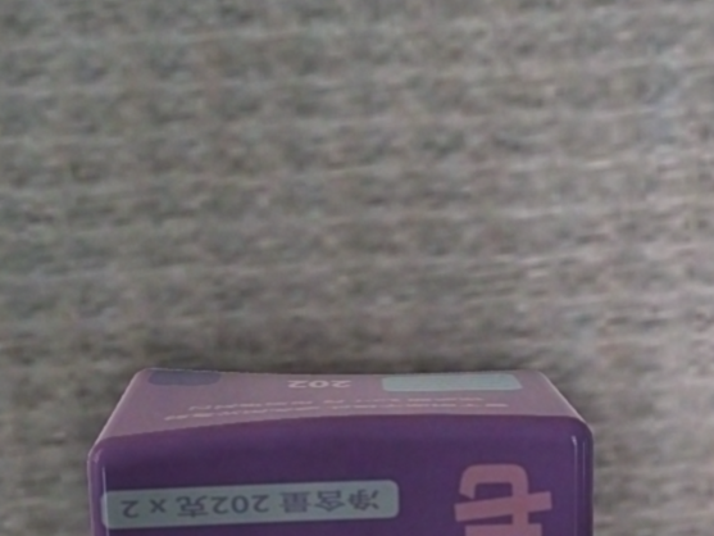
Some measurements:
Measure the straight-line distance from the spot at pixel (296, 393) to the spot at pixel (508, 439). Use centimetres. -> That's roughly 3.6 cm.
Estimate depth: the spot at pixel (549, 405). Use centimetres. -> I'd estimate 15.8 cm.
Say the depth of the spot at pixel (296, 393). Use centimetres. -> Approximately 17.0 cm.
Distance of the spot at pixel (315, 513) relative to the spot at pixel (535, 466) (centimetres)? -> Estimated: 3.0 cm.
